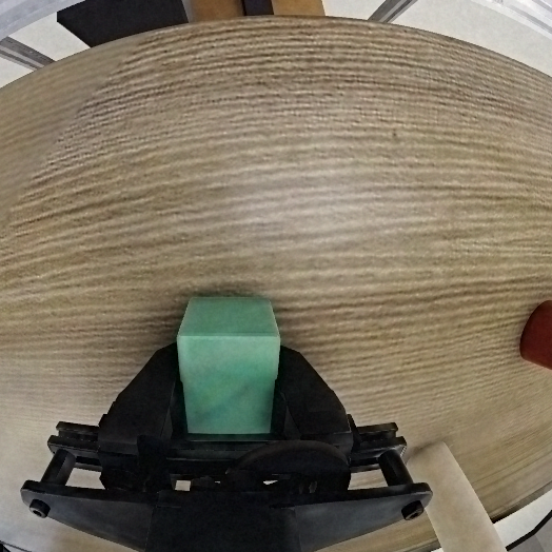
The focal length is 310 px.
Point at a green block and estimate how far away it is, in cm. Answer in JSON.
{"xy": [209, 353], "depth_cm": 8.7}
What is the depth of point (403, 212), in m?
0.100
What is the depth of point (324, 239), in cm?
10.5
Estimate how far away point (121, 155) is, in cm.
9.4
